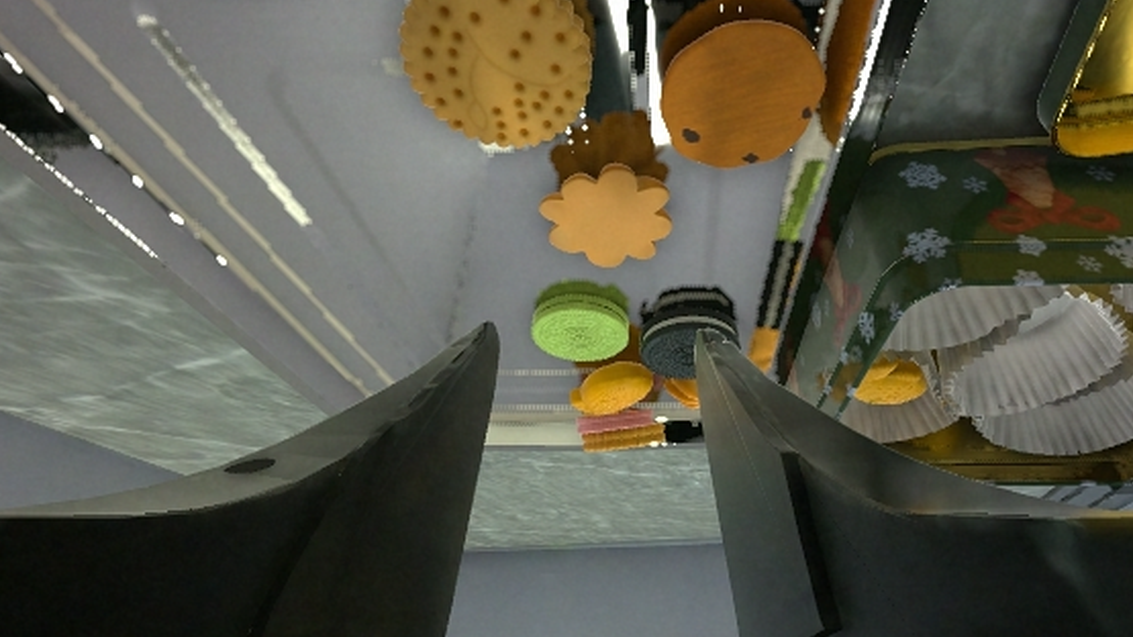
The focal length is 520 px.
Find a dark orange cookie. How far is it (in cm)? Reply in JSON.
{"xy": [742, 70], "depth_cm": 13.1}
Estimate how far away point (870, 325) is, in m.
0.157
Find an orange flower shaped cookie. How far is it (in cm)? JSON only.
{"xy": [633, 207], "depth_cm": 16.3}
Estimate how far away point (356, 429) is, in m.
0.082
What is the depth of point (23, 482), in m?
0.340
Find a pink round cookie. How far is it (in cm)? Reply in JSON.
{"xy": [633, 421], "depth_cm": 27.9}
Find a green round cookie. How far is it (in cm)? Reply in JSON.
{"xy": [599, 333], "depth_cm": 23.2}
